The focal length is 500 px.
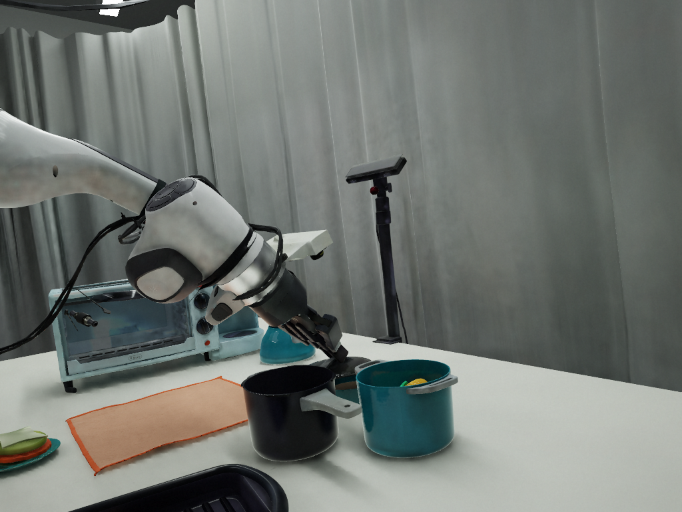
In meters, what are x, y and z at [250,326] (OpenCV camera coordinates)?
(-0.233, 0.182, 1.285)

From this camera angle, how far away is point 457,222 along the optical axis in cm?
106.5

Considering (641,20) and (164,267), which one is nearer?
(164,267)

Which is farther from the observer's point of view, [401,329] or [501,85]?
[401,329]

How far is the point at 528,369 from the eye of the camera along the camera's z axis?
0.824 m

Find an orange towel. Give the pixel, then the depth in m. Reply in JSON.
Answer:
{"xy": [116, 432], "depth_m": 0.741}

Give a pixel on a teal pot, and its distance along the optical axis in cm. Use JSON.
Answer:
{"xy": [411, 421], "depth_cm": 54.2}

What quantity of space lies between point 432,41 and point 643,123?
19.36 inches

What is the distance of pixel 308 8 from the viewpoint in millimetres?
1751

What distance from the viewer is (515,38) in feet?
2.966

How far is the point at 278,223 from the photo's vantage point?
2.119 m

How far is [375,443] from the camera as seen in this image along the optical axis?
22.16 inches

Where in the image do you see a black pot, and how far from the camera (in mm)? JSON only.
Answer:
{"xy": [299, 418], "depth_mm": 564}

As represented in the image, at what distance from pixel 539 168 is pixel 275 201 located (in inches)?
54.35

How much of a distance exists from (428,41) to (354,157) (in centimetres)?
48.6

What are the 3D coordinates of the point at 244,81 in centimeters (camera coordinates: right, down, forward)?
(-42.3, -76.9, 218.4)

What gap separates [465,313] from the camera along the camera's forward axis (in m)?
1.090

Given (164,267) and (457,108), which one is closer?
(164,267)

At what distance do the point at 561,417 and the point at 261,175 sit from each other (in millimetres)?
1769

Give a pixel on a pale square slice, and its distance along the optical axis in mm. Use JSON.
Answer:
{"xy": [14, 437], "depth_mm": 666}

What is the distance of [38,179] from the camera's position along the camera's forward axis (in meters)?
0.599
